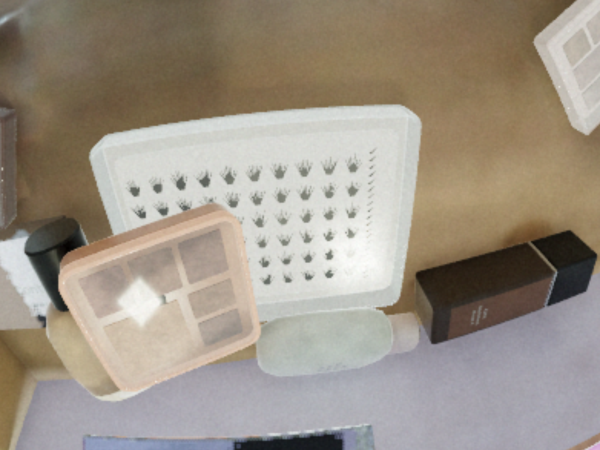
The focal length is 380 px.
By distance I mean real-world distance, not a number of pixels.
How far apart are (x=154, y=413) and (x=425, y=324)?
17.0 centimetres

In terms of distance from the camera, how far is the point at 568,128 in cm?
16.7

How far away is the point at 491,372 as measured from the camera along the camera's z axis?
19.3cm

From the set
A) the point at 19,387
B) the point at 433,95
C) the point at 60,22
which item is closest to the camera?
the point at 60,22

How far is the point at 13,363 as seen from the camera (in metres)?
0.204

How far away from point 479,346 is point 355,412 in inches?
3.47

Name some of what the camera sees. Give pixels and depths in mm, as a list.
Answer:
- peach square eyeshadow palette (174,268): 139 mm
- dark brown foundation bottle (527,278): 180 mm
- pale green lotion bottle (293,357): 170 mm

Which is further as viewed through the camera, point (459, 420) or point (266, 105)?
point (459, 420)

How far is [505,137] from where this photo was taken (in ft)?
0.550

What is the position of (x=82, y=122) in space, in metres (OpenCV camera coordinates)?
(-0.092, -0.045, 0.140)

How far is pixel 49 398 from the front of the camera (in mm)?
212

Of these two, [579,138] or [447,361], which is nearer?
[579,138]

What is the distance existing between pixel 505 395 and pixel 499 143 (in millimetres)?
138

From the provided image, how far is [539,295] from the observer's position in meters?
0.187

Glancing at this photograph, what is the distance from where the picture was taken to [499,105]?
158mm

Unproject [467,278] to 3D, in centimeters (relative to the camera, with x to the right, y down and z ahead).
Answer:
(9.0, 2.8, 19.0)

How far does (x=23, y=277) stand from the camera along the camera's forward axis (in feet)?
0.514

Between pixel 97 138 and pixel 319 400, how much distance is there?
0.577 feet
